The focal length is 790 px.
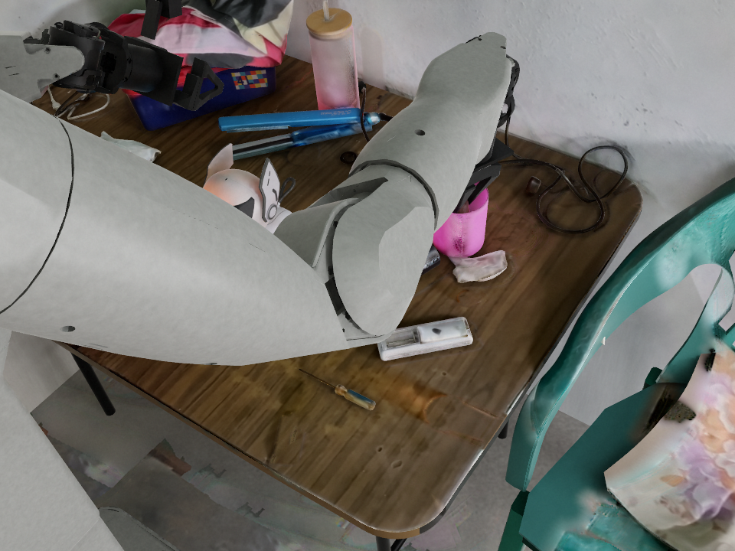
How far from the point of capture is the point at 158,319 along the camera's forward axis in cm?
44.3

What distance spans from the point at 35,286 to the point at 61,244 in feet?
0.079

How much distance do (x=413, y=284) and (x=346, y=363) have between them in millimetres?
427

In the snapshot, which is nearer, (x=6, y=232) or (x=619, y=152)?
(x=6, y=232)

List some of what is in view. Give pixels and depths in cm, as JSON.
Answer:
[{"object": "hair straightener cord", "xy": [555, 167], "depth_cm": 123.7}, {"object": "pink tumbler", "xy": [331, 55], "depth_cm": 127.3}, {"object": "crumpled white wipe", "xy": [466, 272], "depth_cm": 111.3}, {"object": "blue hair straightener", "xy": [327, 126], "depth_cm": 135.2}, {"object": "white remote control", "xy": [403, 347], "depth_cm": 103.5}]

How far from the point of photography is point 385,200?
646 mm

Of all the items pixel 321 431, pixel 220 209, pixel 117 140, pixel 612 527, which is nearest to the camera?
pixel 220 209

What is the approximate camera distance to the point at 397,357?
103.8cm

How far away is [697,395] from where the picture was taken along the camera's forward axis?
1.170 metres

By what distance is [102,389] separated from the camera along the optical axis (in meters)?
1.801

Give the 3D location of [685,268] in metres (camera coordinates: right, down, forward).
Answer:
(0.447, -0.009, 1.089)

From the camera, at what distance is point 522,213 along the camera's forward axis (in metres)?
1.209

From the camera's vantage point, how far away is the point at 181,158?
4.418 feet

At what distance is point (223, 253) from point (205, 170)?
892 millimetres

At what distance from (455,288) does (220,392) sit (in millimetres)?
352

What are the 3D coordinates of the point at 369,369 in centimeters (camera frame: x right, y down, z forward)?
(0.3, 12.2, 103.3)

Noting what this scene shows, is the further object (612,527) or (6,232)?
(612,527)

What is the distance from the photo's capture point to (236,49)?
1.340m
